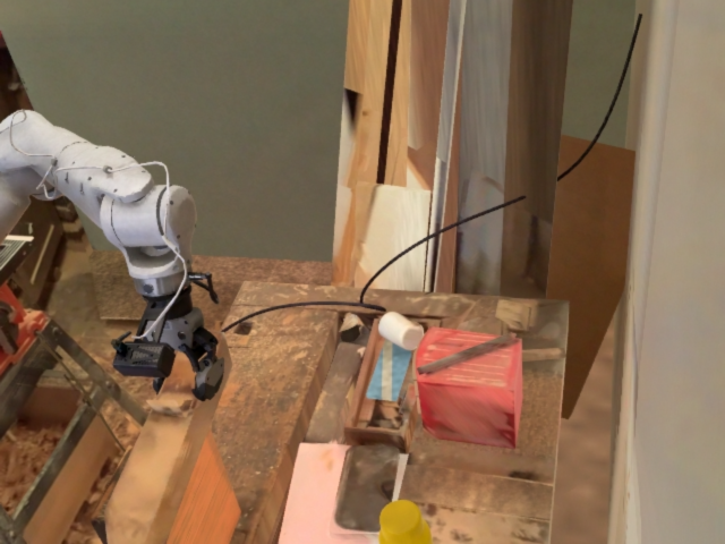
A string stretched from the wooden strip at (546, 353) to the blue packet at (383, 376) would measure 1 foot.
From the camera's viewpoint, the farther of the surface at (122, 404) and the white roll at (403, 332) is the surface at (122, 404).
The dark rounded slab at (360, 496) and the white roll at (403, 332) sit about 1 foot from each other.
